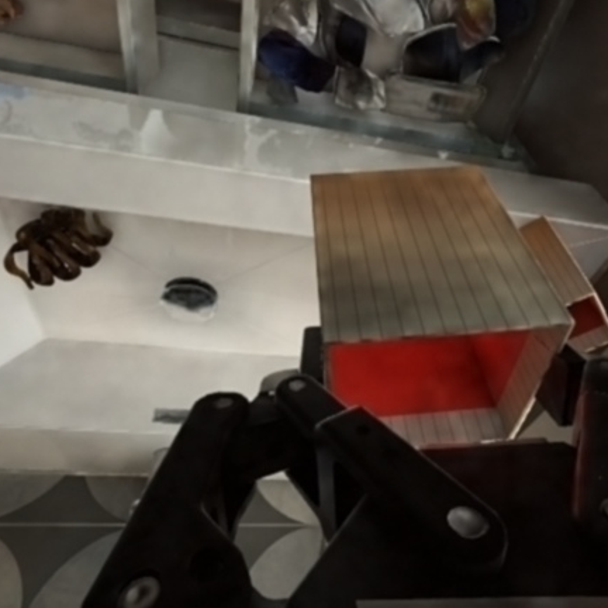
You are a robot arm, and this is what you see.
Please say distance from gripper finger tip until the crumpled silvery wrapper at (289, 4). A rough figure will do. 38 cm
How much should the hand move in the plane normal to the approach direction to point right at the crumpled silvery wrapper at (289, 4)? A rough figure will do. left: 6 cm, up: 19 cm
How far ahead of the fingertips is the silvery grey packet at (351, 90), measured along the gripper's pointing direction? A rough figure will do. 37 cm
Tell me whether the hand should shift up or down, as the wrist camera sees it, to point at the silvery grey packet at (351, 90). up
